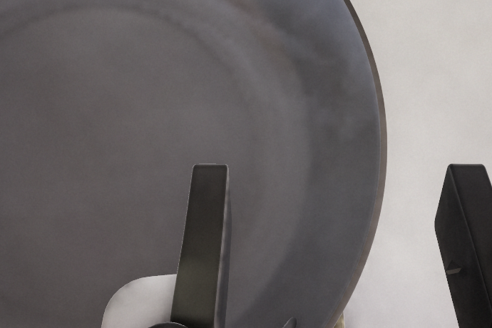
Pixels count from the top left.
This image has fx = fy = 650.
Q1. Tell me whether the surface at column 118, row 263 sits left of the fingers.
A1. yes

Q2. How far the fingers are from the surface at column 83, row 217?
A2. 131 millimetres

Q3. How far is the surface at column 118, row 263 in front of your fingers, counting only the gripper's forward direction?
A3. 45 millimetres

